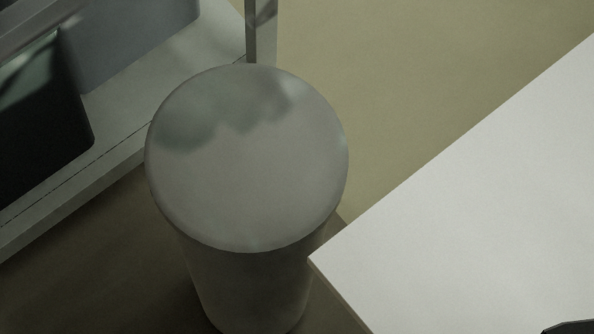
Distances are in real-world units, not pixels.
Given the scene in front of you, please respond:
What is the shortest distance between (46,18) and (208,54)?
0.624 meters

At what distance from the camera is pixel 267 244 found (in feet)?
4.652

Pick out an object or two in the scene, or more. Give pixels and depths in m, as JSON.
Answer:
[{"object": "round grey bin", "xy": [214, 153], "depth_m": 1.453}]

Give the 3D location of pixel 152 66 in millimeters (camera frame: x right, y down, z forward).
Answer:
(-264, -183, 2065)

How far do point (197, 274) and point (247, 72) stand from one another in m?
0.351

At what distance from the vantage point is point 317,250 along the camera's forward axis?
4.296ft

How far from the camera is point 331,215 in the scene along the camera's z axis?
1.458 m

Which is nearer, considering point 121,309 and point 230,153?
point 230,153

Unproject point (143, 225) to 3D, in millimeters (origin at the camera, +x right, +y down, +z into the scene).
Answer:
(-288, 109, 2112)

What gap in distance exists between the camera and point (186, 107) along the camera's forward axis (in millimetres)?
1480

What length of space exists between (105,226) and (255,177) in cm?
74.1

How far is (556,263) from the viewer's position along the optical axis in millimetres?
1310

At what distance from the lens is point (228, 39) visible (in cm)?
209.0

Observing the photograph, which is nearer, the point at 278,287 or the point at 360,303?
the point at 360,303

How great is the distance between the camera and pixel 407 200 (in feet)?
4.381

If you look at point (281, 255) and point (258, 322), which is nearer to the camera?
point (281, 255)

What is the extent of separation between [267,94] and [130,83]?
2.052 feet

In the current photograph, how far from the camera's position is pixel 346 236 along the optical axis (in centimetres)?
131.7
